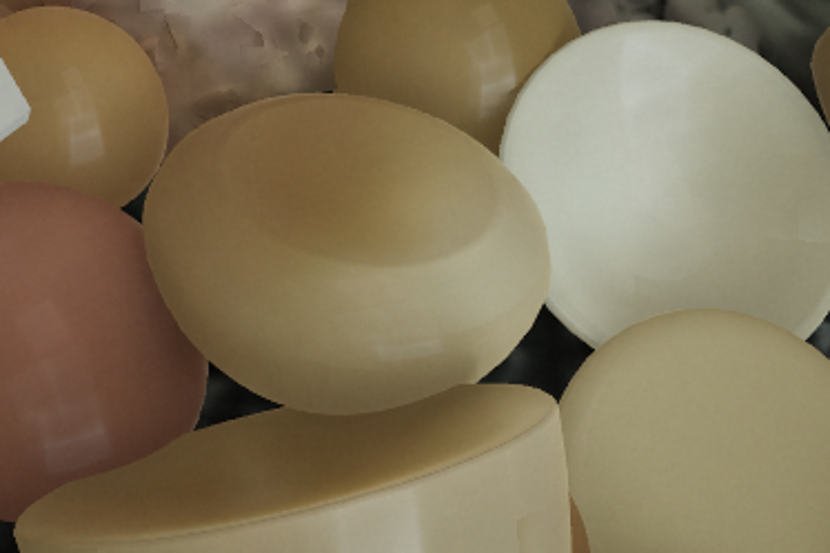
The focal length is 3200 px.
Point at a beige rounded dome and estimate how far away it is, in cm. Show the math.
Location: (356, 285)
Edge pixels: (166, 304), (527, 191)
Size in pixels = √((527 − 166)² + (304 − 191)²) = 378 px
Actual size ≈ 4.6 cm
Distance from the camera = focal length × actual size / size in pixels = 3200 × 4.6 / 378 = 38.9 cm
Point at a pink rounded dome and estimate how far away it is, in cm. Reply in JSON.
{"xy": [43, 296], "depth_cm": 37.2}
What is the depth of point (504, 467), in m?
0.333
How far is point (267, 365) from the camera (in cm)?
36.8
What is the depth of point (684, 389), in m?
0.390
